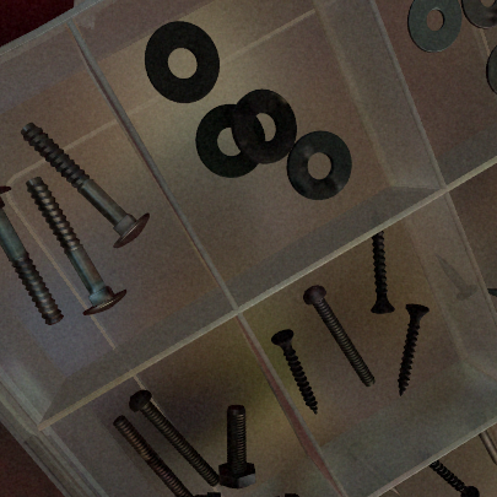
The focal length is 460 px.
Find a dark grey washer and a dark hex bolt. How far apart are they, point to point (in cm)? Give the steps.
Dark grey washer: at (340, 162), depth: about 11.2 cm
Dark hex bolt: at (236, 463), depth: about 12.1 cm
Difference across the image: about 8.1 cm
Depth difference = 12.1 - 11.2 = 0.9 cm
Distance = sqrt(difference across the image^2 + depth difference^2) = sqrt(8.1^2 + 0.9^2) = 8.1 cm
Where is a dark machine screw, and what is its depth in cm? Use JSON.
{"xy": [142, 444], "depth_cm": 11.9}
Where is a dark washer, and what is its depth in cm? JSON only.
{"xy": [217, 160], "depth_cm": 10.7}
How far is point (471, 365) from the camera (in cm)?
13.1
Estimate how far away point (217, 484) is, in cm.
12.6
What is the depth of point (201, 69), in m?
0.102
